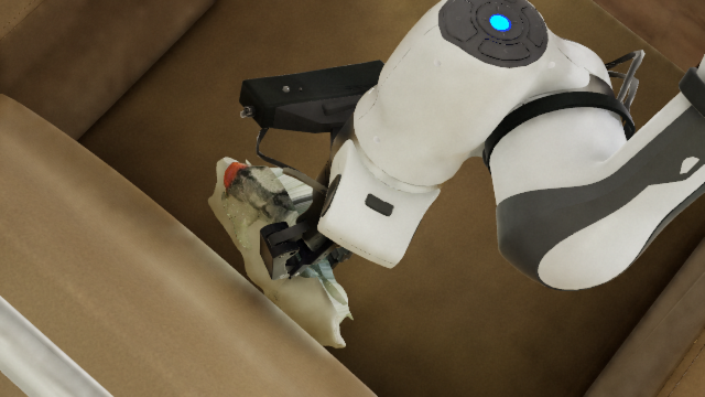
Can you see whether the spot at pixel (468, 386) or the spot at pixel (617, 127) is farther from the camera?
the spot at pixel (468, 386)
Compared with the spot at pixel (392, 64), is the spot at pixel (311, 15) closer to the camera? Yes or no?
no
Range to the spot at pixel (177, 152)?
107 cm
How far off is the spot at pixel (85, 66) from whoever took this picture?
98 cm
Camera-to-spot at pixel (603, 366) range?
106 cm
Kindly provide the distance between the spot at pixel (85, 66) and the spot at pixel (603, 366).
59 cm
